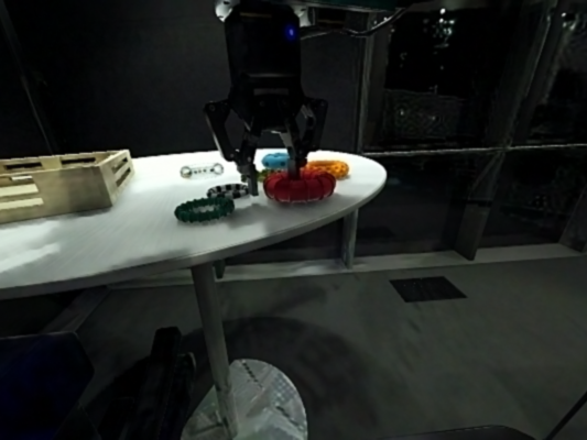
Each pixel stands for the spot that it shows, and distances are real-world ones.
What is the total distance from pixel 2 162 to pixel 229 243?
1.884 ft

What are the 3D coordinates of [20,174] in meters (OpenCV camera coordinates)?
(-0.302, -0.051, 0.248)

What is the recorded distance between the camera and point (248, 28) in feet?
0.675

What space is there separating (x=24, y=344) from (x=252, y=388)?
1275 mm

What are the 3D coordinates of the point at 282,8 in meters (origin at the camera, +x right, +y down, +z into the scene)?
(-0.011, -0.190, 0.211)

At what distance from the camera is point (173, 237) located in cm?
21.0

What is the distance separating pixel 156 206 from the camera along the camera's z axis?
0.298 metres

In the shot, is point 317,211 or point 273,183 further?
point 273,183

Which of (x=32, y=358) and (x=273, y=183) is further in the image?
(x=273, y=183)

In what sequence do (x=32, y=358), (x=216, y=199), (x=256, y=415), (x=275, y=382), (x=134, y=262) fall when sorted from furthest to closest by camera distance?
(x=275, y=382), (x=256, y=415), (x=216, y=199), (x=134, y=262), (x=32, y=358)

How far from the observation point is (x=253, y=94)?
0.796ft

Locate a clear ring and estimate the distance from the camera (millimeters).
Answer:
[202, 171], 429 millimeters

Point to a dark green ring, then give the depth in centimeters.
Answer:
[208, 216], 23.3 centimeters

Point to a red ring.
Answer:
(310, 191)

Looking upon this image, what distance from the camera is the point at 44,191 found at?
262 mm

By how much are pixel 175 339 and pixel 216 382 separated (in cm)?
79.9

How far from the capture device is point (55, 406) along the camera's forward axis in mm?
74

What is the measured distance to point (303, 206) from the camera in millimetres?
276

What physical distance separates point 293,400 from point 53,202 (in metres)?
1.166

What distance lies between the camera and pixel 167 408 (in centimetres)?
17.0
